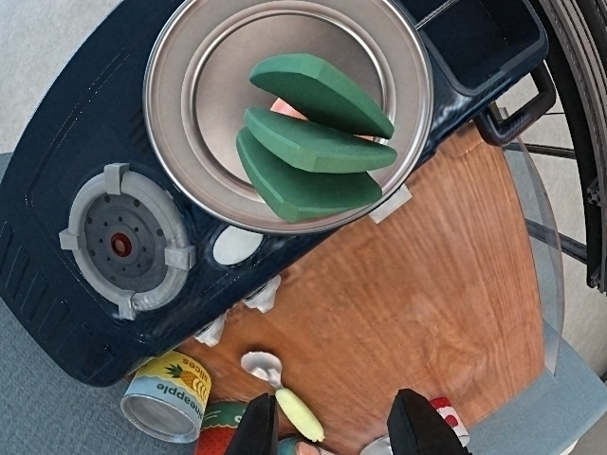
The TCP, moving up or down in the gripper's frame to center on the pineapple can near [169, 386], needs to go 0.05 m down.
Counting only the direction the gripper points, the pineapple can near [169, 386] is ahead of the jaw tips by 0.05 m.
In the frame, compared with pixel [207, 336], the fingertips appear lower.
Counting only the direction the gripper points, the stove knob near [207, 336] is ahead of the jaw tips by 0.06 m.
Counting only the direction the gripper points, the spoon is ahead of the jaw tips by 0.08 m.
